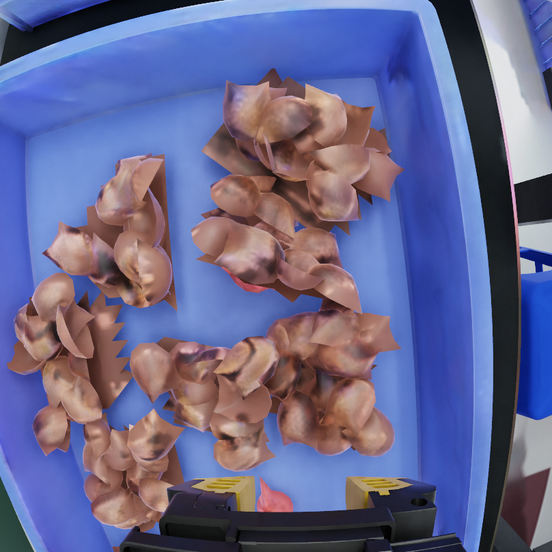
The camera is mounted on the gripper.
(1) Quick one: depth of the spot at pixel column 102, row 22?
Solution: 22.0 centimetres
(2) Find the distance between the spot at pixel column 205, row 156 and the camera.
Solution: 22.4 centimetres
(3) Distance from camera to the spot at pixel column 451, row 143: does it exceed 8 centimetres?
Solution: yes
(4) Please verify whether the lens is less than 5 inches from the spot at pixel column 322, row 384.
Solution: no
